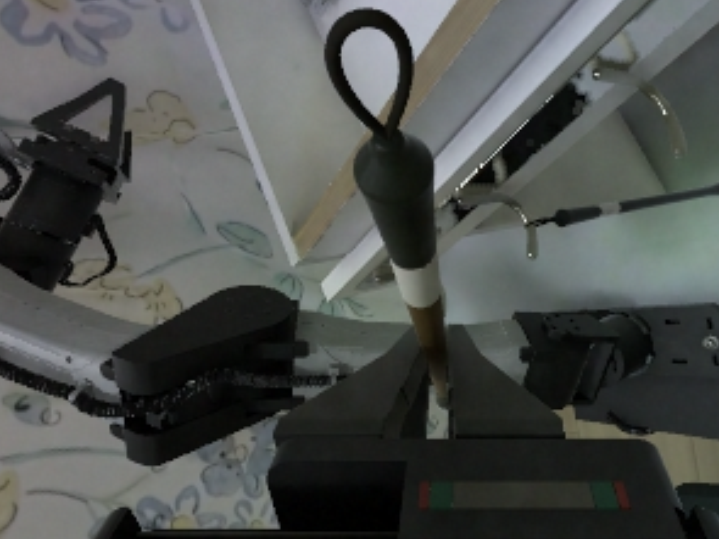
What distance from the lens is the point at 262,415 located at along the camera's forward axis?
43.1cm

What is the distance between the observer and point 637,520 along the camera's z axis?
0.071 meters

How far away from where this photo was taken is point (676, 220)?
0.453m

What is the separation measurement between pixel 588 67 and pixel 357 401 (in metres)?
0.125

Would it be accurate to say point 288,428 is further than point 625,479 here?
Yes

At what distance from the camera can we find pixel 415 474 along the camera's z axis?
0.280 ft

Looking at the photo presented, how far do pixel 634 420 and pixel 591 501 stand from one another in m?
0.523

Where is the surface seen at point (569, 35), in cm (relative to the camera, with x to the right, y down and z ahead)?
(6.2, -6.9, 14.4)

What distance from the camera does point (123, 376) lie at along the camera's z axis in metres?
0.359

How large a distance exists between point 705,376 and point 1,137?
667mm

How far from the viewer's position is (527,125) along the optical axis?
0.177 m

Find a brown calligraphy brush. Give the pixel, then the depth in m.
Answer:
(388,186), 0.060 m

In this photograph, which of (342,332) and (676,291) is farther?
(676,291)

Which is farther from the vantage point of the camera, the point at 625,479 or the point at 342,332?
the point at 342,332

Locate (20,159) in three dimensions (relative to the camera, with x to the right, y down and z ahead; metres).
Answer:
(-0.286, -0.094, 0.523)

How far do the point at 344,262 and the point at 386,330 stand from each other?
17.7cm

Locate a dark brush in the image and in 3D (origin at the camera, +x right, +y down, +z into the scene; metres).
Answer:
(564,218), at (0.101, -0.025, 0.240)

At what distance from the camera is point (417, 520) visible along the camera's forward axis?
0.255 feet

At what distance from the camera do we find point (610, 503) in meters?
0.074
